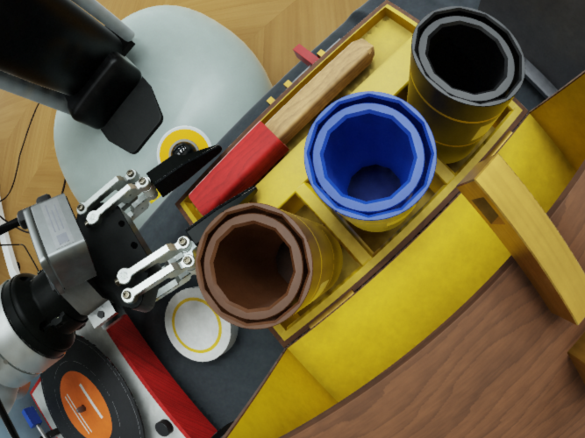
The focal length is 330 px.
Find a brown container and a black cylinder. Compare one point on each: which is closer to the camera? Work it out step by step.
Brown container: pixel (317, 242), depth ~ 17.4 cm
Black cylinder: pixel (488, 72), depth ~ 15.4 cm
Comparison: 15.4 < 17.4
Closer: black cylinder
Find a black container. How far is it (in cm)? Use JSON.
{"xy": [457, 137], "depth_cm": 17.4}
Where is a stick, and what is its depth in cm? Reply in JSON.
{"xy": [330, 83], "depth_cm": 22.3}
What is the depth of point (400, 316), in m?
0.20
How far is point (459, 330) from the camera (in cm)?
6.4
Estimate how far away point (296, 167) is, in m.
0.23
